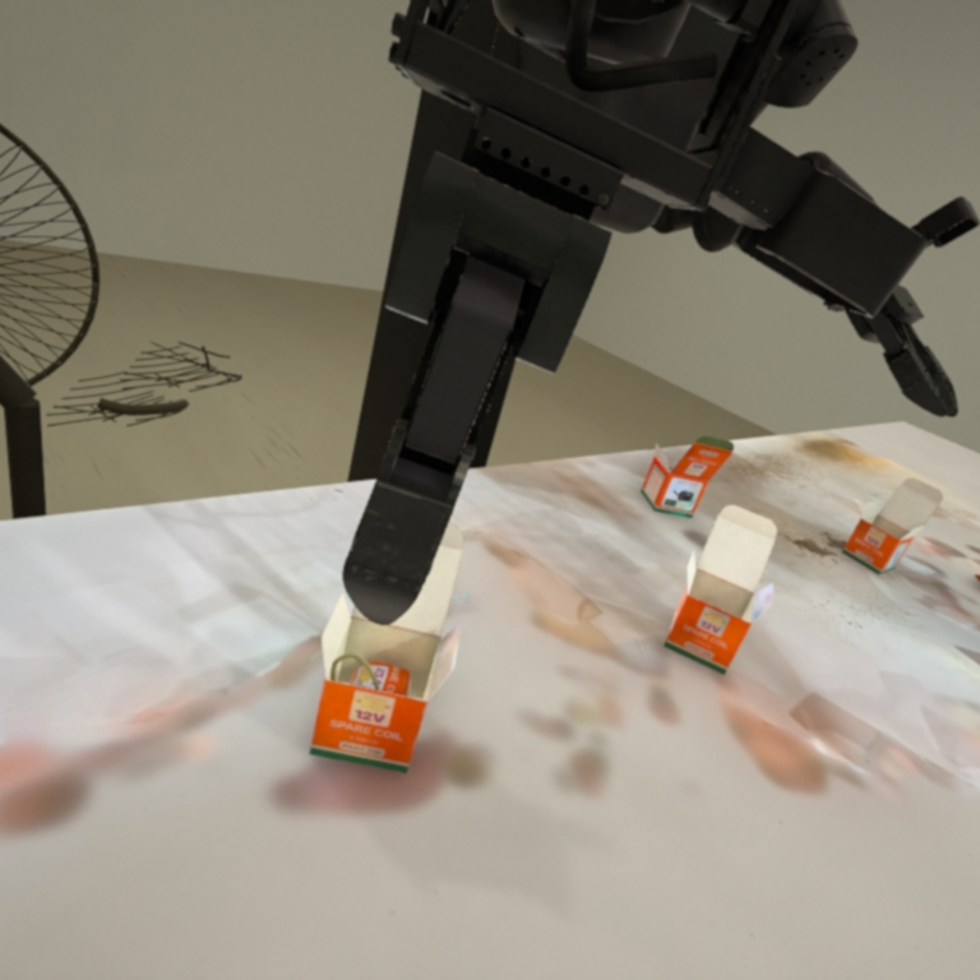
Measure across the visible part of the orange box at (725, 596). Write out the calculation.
Actual size ≈ 12.6 cm
Edges: (703, 664), (753, 513)
Size in pixels = √((753 − 703)² + (664 − 513)²) = 159 px
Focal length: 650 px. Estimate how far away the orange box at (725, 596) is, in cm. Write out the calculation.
Depth = focal length × actual size ÷ size in pixels = 650 × 12.6 ÷ 159 = 51.5 cm
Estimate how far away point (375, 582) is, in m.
0.224
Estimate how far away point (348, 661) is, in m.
0.347
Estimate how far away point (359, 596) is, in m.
0.238
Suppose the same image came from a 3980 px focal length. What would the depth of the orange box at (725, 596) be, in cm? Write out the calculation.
Depth = focal length × actual size ÷ size in pixels = 3980 × 12.6 ÷ 159 = 315.4 cm
